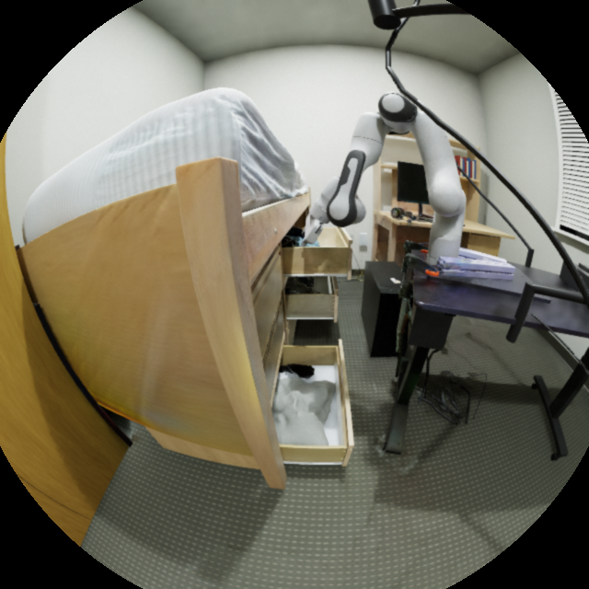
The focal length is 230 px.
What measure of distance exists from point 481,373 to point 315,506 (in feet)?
4.070

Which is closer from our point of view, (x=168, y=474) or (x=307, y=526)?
(x=307, y=526)

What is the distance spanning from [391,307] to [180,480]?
1.339 meters

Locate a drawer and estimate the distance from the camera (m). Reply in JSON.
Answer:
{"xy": [320, 359], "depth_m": 1.216}

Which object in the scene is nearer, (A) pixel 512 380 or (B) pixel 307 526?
(B) pixel 307 526

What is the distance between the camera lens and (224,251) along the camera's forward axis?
25.8 centimetres

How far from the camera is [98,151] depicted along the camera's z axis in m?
0.320

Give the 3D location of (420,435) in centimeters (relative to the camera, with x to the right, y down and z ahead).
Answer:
(58.2, 65.4, 80.4)

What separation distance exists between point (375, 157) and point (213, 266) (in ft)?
2.116

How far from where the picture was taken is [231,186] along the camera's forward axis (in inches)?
9.79

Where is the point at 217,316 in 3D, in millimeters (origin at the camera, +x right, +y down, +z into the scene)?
(-106, 30, 301)

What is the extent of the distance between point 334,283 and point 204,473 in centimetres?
112.0

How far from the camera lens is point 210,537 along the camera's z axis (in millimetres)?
446

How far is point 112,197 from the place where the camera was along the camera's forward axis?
33.3 centimetres

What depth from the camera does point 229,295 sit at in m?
0.284

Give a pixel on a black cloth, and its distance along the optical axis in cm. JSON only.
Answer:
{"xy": [296, 369], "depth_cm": 115.3}

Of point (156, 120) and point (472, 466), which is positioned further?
point (472, 466)

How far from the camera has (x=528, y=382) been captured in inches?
33.38

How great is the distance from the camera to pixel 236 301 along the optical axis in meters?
0.289
